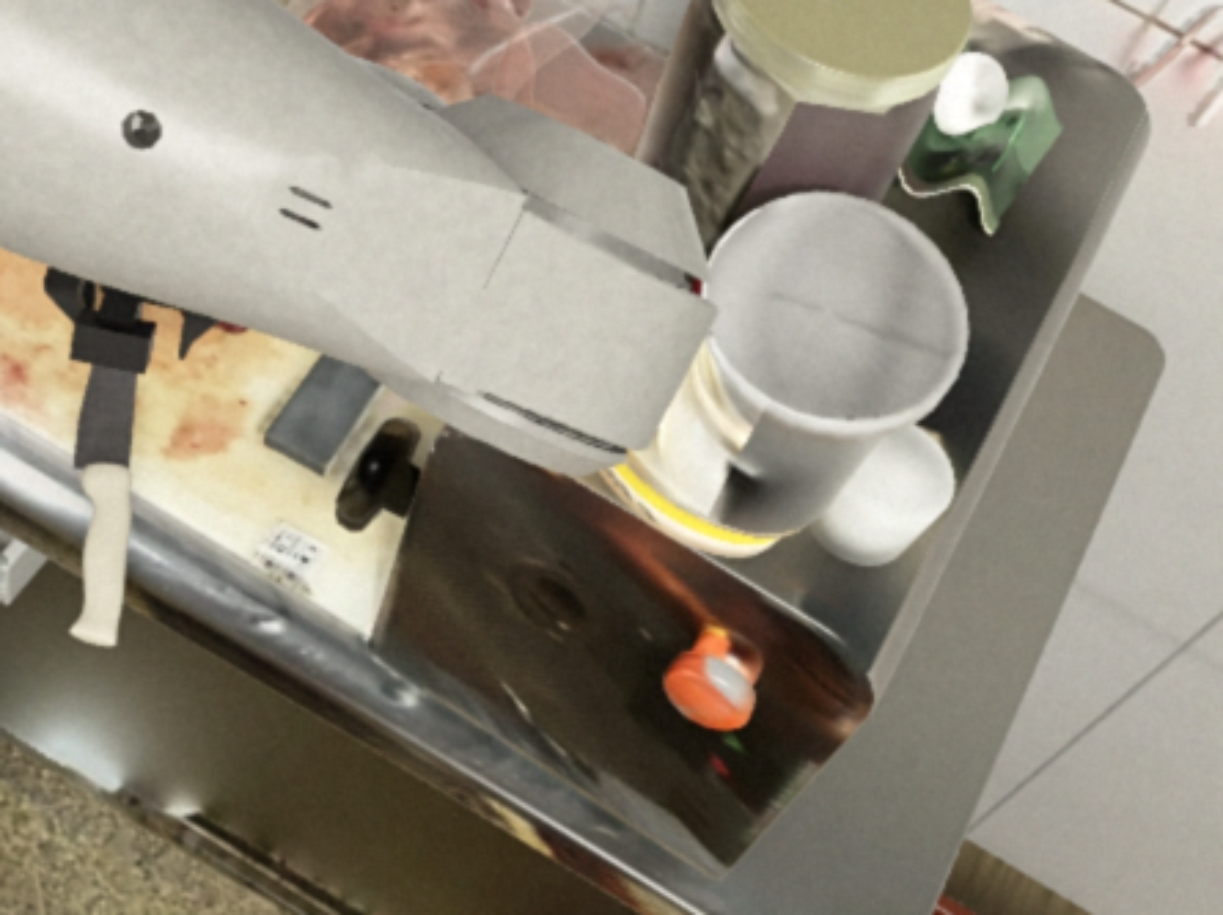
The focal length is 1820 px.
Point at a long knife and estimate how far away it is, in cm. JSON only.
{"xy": [108, 490], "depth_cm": 116.6}
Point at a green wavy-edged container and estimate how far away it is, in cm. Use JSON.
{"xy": [968, 155], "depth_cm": 103.9}
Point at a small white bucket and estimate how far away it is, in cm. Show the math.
Location: (746, 424)
Edges: (670, 479), (919, 230)
Apparent size = √((919 - 670)² + (479 - 230)²) = 352 px
Real size ≈ 15.9 cm
Depth = focal length · real size / apparent size = 1820 · 15.9 / 352 = 82.2 cm
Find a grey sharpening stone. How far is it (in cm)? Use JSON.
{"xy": [328, 410], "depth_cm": 123.0}
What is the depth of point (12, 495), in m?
1.189
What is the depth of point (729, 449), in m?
0.805
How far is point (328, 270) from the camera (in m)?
0.533
